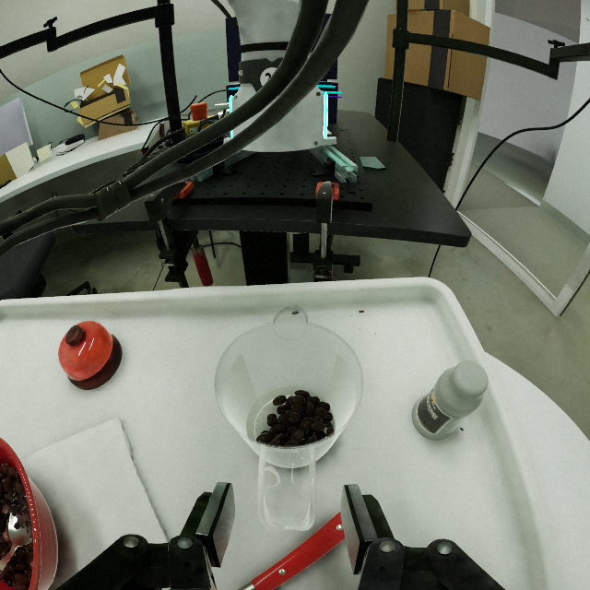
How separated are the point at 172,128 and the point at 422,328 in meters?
0.618

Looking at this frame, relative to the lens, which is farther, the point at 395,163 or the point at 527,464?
the point at 395,163

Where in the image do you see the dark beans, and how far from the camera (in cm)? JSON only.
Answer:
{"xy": [288, 422], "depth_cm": 20.2}

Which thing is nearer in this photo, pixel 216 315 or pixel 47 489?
pixel 47 489

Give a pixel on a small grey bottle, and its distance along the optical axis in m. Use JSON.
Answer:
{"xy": [438, 407], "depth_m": 0.178}

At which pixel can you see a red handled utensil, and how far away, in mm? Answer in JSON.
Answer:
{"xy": [296, 559], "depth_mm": 131}

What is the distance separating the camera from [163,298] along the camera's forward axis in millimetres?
284

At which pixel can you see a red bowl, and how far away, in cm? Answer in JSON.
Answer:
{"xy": [37, 497], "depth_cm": 11.5}

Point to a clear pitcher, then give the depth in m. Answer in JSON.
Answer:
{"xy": [243, 398], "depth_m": 0.199}

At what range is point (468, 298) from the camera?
1344 millimetres

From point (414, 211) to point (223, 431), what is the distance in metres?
0.338

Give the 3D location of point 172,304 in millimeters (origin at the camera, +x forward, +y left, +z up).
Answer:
(289, 130, -10)

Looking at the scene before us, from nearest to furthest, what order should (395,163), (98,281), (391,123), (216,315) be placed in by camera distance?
(216,315) < (395,163) < (391,123) < (98,281)

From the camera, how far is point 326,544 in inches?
5.44

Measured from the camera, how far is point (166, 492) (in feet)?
0.550

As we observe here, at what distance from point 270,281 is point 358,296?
0.742 feet

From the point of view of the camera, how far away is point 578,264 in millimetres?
1016

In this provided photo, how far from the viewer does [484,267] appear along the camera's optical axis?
153.4 centimetres

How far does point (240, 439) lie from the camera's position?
8.05 inches

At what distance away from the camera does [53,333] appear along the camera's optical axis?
10.74 inches

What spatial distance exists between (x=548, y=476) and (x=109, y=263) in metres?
2.054

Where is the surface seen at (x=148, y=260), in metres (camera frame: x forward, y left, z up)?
(1.589, 0.883, 0.209)
